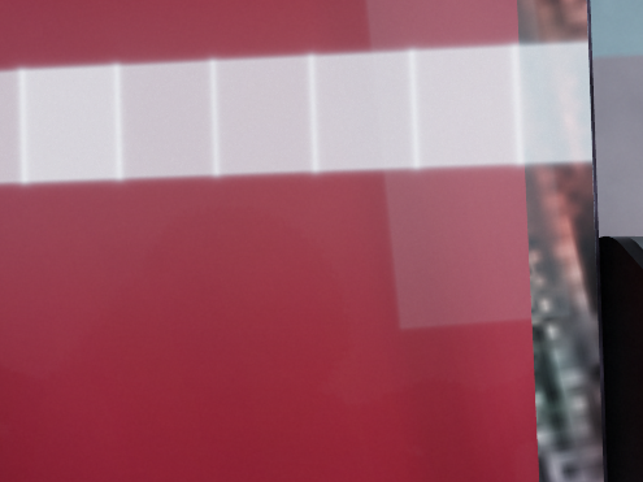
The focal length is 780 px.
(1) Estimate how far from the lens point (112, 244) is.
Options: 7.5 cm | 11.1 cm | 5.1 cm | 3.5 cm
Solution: 7.5 cm
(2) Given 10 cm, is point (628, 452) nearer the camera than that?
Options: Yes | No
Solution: Yes
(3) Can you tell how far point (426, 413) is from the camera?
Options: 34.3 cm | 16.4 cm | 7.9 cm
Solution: 7.9 cm
